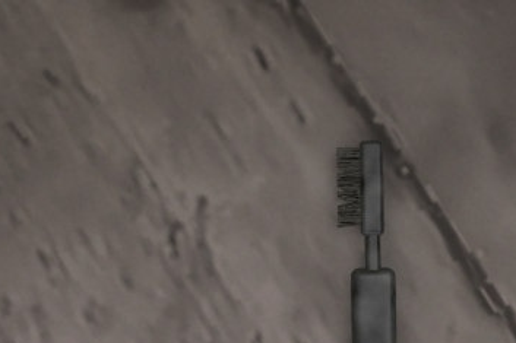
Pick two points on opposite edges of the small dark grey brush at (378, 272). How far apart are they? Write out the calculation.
True size ≈ 1.6 cm
Edge pixels: (350, 275), (394, 271)
Apparent size = √((394 - 350)² + (275 - 271)²) = 44 px
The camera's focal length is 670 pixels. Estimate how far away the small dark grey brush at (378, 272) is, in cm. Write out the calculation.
Depth = focal length × true size / apparent size = 670 × 1.6 / 44 = 24.4 cm
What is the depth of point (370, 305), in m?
0.250
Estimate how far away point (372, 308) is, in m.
0.250
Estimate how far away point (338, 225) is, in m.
0.250
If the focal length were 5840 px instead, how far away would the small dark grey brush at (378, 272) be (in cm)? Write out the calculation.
Depth = focal length × true size / apparent size = 5840 × 1.6 / 44 = 212.4 cm
